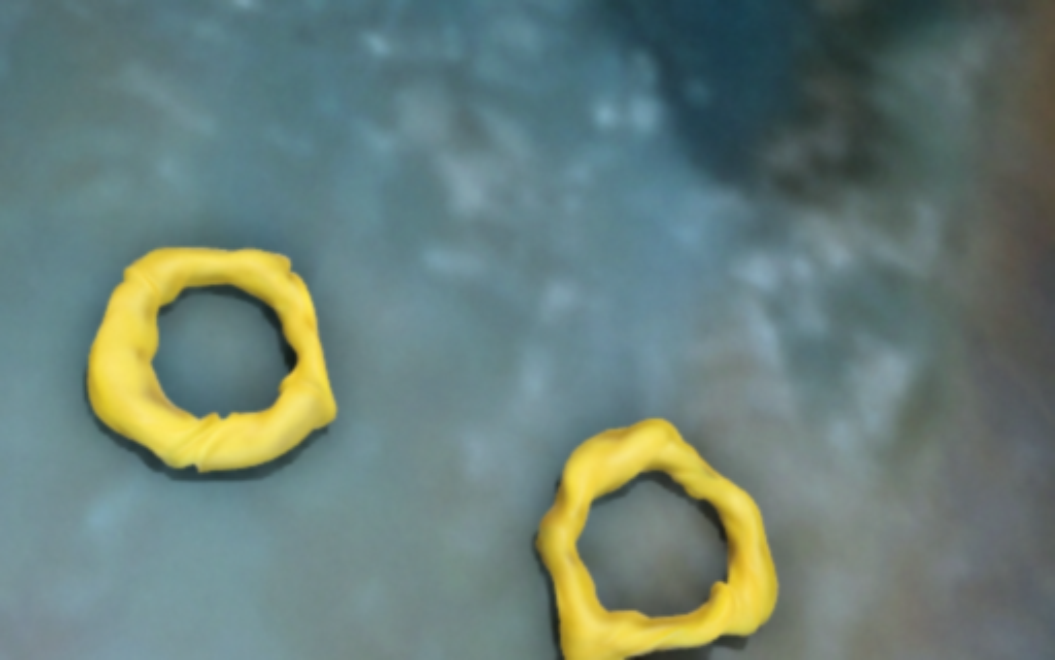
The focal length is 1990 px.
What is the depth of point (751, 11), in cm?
55.8
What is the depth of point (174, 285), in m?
0.450
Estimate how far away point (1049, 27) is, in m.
0.594
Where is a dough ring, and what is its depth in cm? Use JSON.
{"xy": [555, 547], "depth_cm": 44.9}
